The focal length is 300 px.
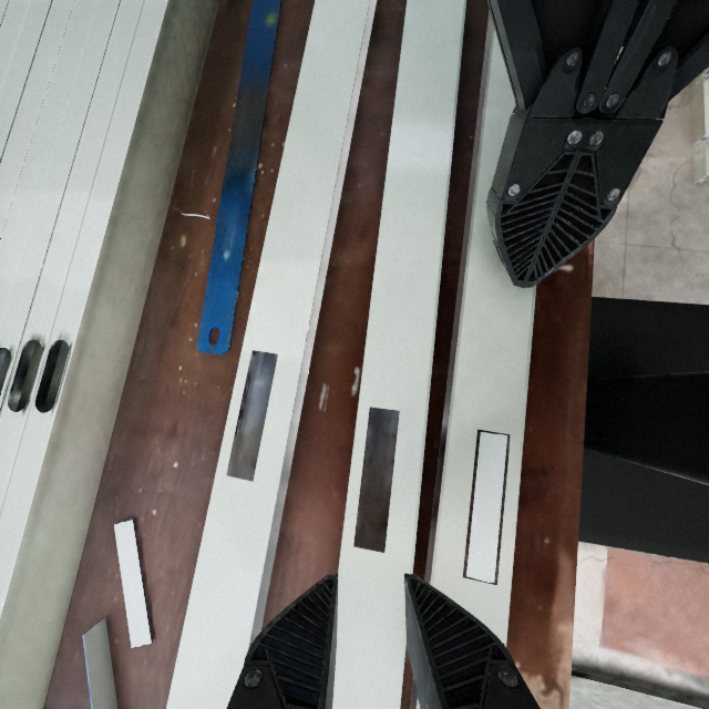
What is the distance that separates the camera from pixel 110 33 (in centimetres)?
20.5

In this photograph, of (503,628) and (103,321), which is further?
(103,321)

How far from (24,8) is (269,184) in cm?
22.0

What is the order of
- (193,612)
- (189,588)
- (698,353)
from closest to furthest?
(193,612) → (189,588) → (698,353)

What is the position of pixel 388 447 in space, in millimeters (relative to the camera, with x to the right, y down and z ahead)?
(21, 58, 186)

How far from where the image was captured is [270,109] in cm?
23.0

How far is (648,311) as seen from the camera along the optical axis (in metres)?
0.686

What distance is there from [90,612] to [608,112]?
1.255 ft

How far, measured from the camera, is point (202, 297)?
216 mm

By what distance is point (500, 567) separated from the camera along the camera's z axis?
0.506ft

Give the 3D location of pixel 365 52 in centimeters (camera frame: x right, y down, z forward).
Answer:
(0.8, -22.9, 22.5)

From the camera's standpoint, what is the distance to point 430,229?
0.598 ft

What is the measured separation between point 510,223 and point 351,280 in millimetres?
100

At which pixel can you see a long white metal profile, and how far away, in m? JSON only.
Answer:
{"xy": [36, 523], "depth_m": 0.171}

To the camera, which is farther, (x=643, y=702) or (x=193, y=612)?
(x=643, y=702)

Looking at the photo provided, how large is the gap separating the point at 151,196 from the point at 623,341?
35.55 inches

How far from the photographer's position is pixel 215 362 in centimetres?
20.8

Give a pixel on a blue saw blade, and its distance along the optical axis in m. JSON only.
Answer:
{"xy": [226, 237], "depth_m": 0.218}

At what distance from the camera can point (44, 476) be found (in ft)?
0.564
